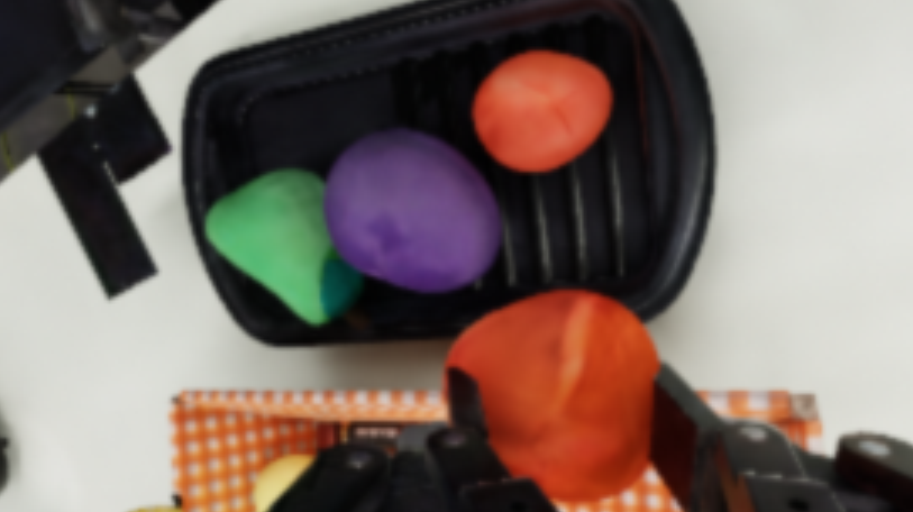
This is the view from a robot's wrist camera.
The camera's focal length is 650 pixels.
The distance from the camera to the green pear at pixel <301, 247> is 30 centimetres.
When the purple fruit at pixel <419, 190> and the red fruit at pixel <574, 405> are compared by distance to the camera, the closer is the red fruit.
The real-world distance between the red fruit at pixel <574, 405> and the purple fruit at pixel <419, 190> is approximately 14 centimetres.
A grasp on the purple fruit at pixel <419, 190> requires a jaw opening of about 8 centimetres.
